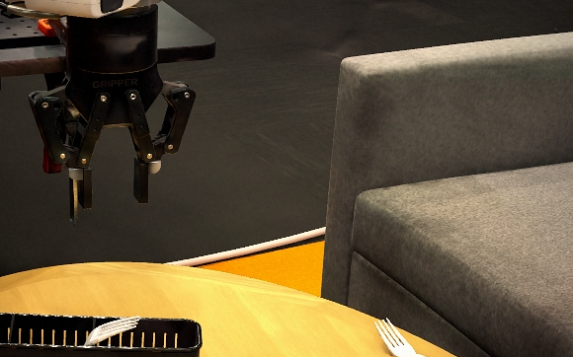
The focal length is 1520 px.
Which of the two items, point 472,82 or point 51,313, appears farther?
point 472,82

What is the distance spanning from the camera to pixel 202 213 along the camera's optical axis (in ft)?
10.64

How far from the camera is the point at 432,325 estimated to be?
2.17 m

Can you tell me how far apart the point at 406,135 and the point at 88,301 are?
817 mm

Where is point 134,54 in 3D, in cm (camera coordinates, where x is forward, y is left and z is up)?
(123.8, 12.3, 10.1)

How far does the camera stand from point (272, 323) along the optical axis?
161.6 cm

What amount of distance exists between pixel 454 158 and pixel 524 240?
0.891ft

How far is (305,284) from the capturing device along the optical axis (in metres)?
2.96

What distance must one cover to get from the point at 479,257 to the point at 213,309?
0.58 m

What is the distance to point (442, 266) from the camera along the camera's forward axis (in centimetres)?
211.5

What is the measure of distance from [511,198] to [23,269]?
3.515 feet

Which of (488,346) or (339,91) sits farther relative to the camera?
(339,91)

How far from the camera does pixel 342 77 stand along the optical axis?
2295mm

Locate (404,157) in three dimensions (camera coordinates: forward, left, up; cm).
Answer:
(233.3, -18.1, 3.3)

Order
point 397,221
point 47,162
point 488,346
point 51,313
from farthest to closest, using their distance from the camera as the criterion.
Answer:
point 397,221 > point 488,346 > point 47,162 > point 51,313

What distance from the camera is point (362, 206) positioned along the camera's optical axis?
228.9 centimetres

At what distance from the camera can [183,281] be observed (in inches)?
66.64

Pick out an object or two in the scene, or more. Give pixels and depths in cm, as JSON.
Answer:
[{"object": "white fork", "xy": [120, 325], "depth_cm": 132.1}, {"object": "plastic utensil", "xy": [404, 349], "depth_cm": 157.6}]
